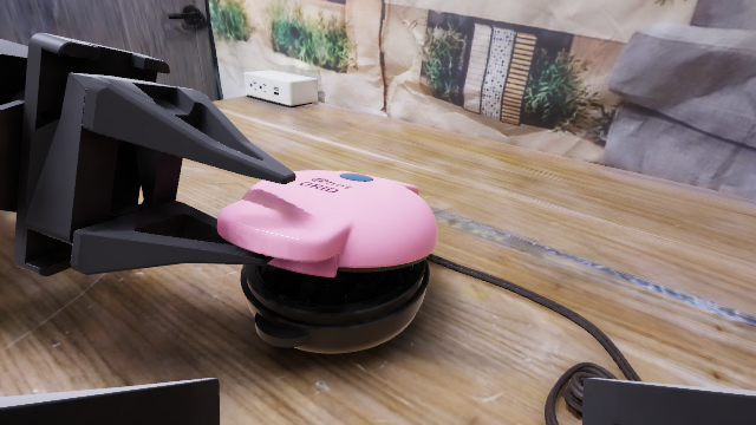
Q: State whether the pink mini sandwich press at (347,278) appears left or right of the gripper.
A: left
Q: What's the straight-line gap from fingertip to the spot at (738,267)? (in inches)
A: around 14.4 in
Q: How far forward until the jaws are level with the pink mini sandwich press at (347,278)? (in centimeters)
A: around 13.3 cm
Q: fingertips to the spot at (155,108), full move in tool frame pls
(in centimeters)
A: 9.5 cm left, then 9.1 cm up, then 5.5 cm forward
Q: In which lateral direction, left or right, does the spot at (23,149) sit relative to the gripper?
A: left
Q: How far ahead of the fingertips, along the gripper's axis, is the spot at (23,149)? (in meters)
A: around 0.058 m
